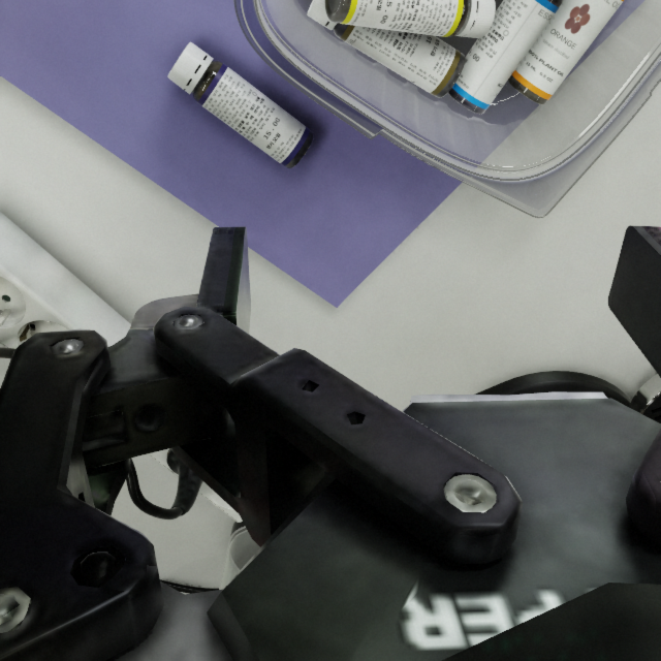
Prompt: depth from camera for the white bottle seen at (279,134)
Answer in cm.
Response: approx. 36.4 centimeters

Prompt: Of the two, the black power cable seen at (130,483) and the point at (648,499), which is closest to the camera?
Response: the point at (648,499)

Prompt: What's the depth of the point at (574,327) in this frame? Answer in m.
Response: approx. 0.460 meters

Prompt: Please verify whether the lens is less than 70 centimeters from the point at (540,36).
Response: yes

